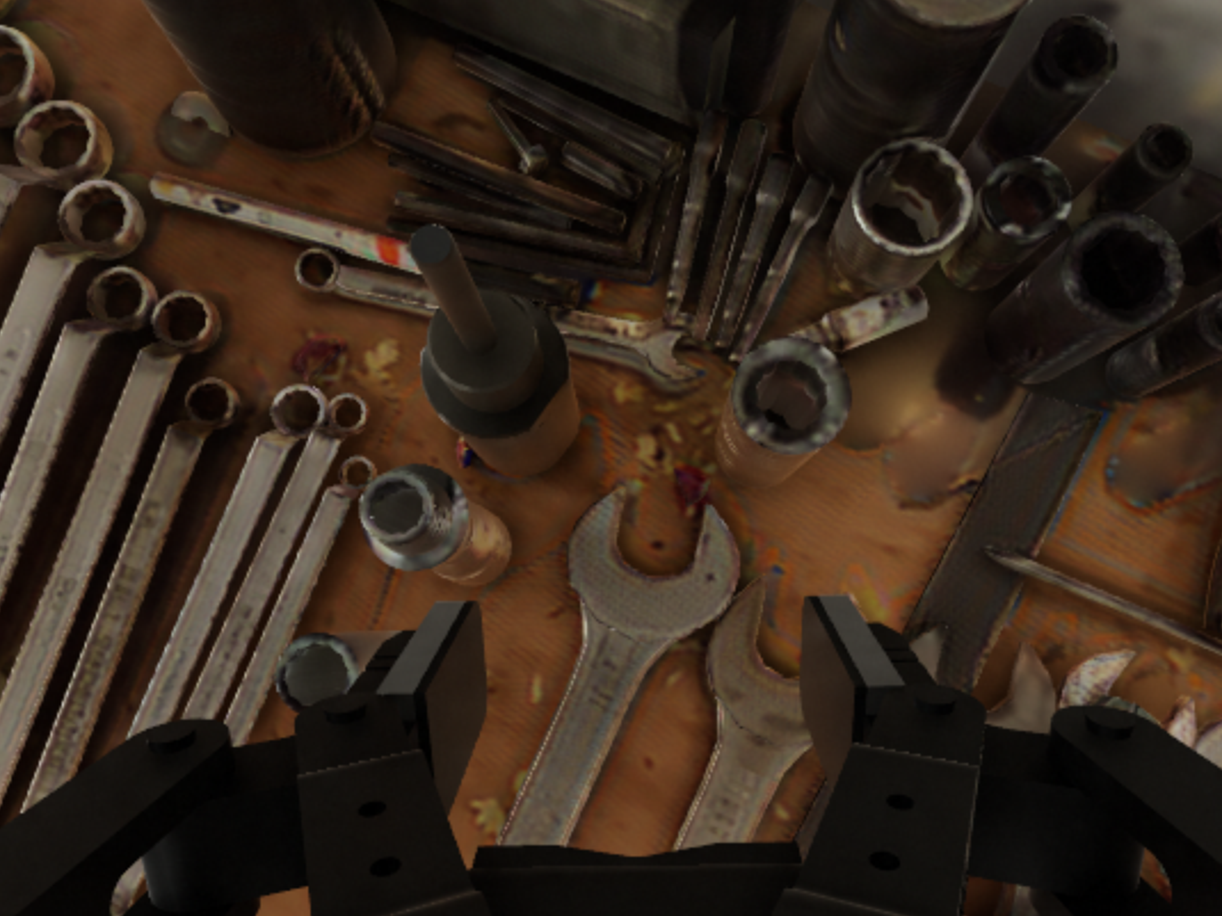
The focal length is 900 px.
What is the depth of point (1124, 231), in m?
0.238
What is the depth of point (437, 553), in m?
0.207
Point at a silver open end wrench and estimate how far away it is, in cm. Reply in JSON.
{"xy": [611, 659], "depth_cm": 27.5}
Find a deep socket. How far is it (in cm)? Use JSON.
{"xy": [786, 426], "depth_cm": 27.5}
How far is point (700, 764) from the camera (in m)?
0.279
